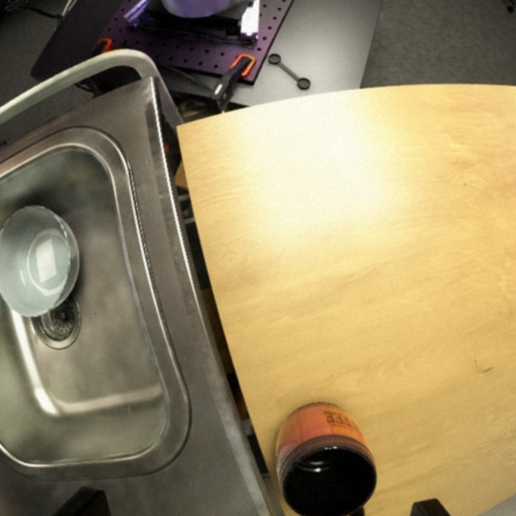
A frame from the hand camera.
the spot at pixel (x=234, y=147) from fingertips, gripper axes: left by 1.9 inches, up by 8.8 inches and forward by 10.0 inches
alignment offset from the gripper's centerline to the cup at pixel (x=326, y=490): right by 2.1 inches and down by 5.9 inches
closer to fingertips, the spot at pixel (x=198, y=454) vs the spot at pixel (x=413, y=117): the spot at pixel (x=198, y=454)
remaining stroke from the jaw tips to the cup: 8.7 inches
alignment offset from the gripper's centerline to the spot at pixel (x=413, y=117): right by 6.6 inches and up by 11.0 inches
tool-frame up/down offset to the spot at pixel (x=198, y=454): down by 5.2 inches
